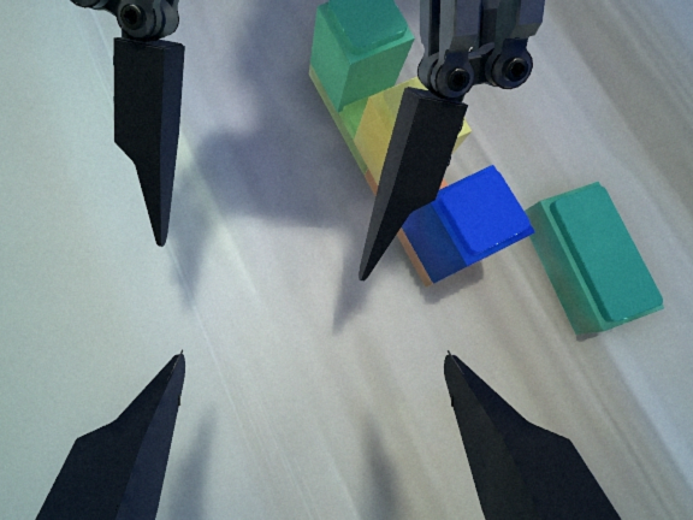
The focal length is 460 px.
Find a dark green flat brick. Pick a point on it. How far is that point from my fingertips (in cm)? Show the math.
Where the fingertips would meet: pixel (312, 349), depth: about 12.2 cm
Dark green flat brick: pixel (573, 237), depth: about 20.6 cm
Ahead = object depth - fingertip depth = 20.6 - 12.2 = 8.4 cm
Right of the fingertips: about 12.0 cm
Down from the fingertips: about -3.4 cm
Straight-line distance = sqrt(ahead^2 + right^2 + down^2) = sqrt(8.4^2 + 12.0^2 + (-3.4)^2) = 15.0 cm
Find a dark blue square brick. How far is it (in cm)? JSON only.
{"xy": [483, 224], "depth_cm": 17.4}
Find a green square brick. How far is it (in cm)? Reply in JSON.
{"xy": [379, 43], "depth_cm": 19.4}
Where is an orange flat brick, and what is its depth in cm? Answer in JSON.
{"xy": [421, 275], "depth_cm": 22.0}
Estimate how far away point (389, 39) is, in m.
0.194
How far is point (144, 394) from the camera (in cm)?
9.9
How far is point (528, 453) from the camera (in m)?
0.082
